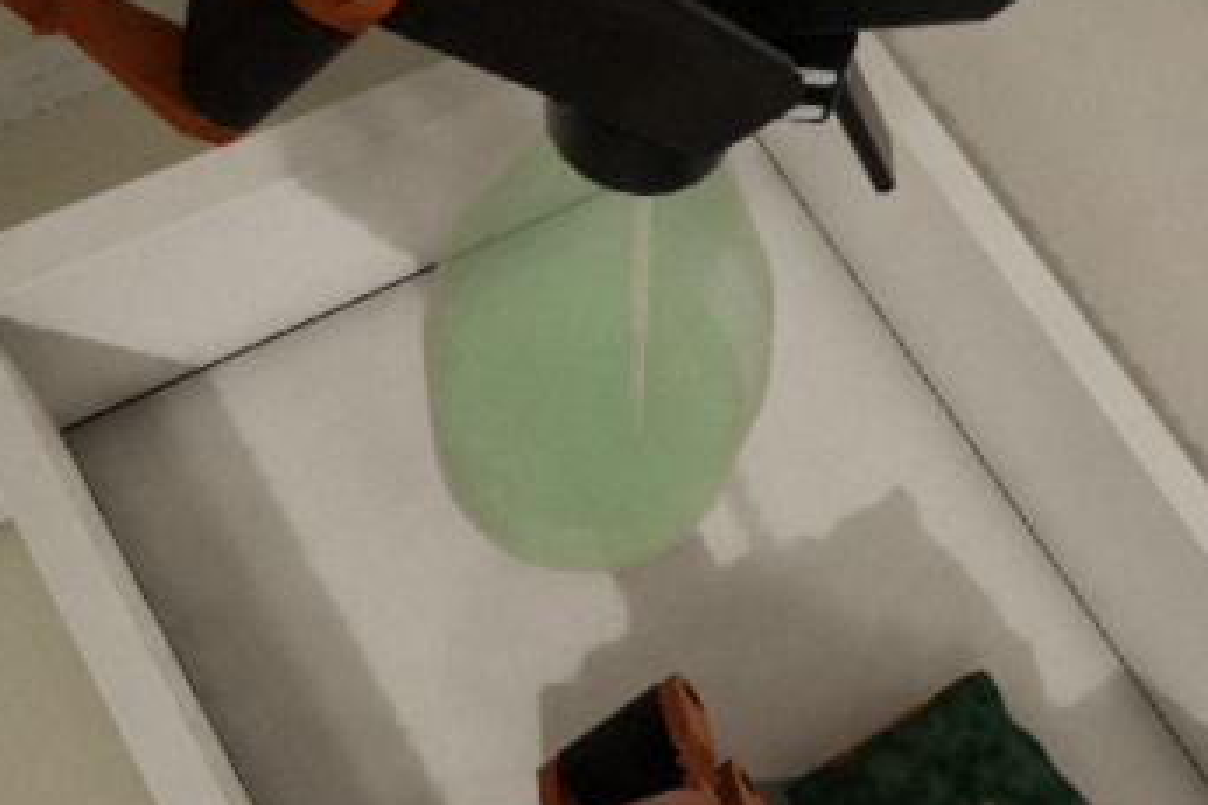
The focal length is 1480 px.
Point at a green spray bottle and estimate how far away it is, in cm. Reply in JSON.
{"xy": [544, 334], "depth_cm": 27.0}
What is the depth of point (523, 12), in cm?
18.2
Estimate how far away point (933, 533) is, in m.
0.393
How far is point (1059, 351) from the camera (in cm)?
34.7
